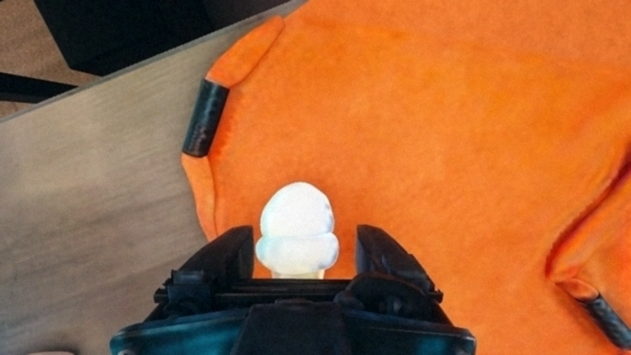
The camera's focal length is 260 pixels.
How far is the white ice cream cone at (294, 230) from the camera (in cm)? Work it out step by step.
Actual size ≈ 3.5 cm
Edges: (260, 230), (332, 231)
Size in the image = sqrt((332 - 260)^2 + (231 - 230)^2) = 72 px
Depth = focal length * actual size / size in the image = 260 * 3.5 / 72 = 12.6 cm
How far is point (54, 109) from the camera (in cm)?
14.1
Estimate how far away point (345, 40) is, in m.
0.13
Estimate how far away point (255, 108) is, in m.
0.14
